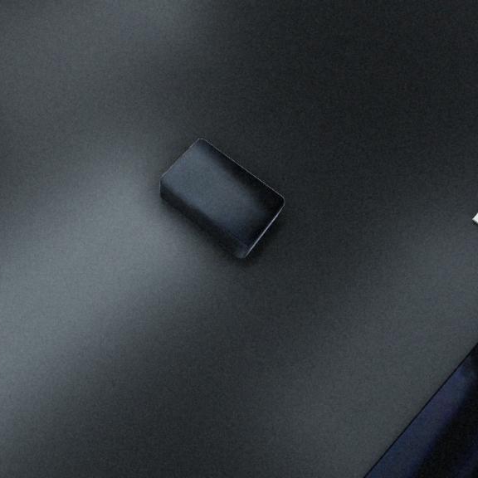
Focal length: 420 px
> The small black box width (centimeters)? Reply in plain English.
The small black box is approximately 3.2 centimetres in width.
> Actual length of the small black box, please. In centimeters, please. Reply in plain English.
The overall length of the small black box works out to 4.7 centimetres.
